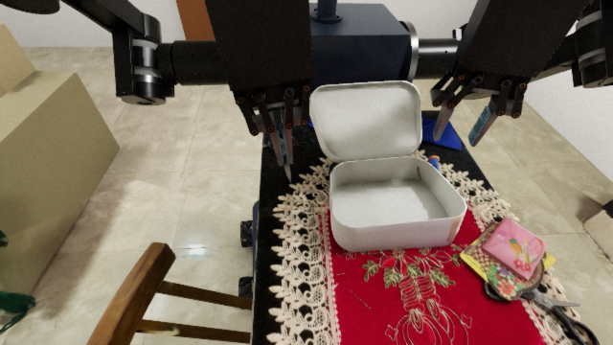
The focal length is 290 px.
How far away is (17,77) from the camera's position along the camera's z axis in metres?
1.501

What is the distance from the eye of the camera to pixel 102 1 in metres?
0.479

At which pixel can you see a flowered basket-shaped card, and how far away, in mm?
(498, 276), 380 mm

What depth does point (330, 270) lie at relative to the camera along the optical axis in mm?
384

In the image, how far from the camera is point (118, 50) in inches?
21.96

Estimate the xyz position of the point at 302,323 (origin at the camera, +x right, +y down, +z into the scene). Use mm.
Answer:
(-5, 178, 339)

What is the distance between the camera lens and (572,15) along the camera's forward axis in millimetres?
302

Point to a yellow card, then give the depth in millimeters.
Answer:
(472,264), 393 millimeters

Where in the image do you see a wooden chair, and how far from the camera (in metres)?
(140, 296), 0.514 metres

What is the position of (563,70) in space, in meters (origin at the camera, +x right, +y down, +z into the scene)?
(0.498, -0.198, 0.557)

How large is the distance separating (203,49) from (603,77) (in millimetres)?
707

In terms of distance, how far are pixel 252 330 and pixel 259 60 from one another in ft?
0.980

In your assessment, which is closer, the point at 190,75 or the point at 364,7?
the point at 190,75

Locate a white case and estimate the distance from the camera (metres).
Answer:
(390, 194), 0.473 metres

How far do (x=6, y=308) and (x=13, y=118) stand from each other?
0.837 m

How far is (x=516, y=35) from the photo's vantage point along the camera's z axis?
1.064 ft

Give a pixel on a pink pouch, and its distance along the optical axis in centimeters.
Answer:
(509,253), 39.2 centimeters

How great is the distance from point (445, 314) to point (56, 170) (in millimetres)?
1867

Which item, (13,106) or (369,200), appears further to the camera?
(13,106)

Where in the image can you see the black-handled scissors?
(567,321)

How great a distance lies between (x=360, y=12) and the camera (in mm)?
627

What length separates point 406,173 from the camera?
1.621 feet

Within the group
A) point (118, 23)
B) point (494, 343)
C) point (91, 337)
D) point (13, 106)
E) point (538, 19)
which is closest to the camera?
point (538, 19)
